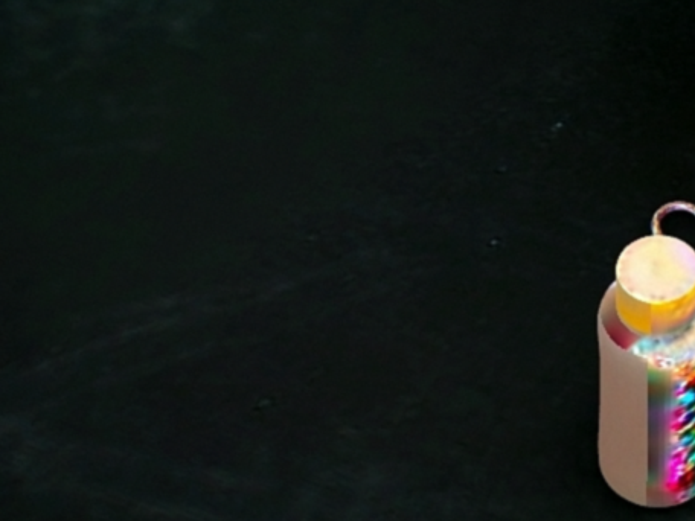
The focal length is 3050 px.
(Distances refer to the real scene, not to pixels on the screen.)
Input: what is distance between point (316,439) and point (174,444)
Output: The distance is about 0.07 meters.
Input: How far back from the lens is point (194,93)?
Output: Looks like 1.67 meters.
Input: At what distance from the camera does point (518,98) appear?
Output: 1.65 meters.
Input: is the camera less than 3.5 meters away from point (269,387)
Write 1 for yes and 0 for no.
Output: 1
Input: Estimate how far from the lens point (11,140) is.
Output: About 1.66 meters from the camera.
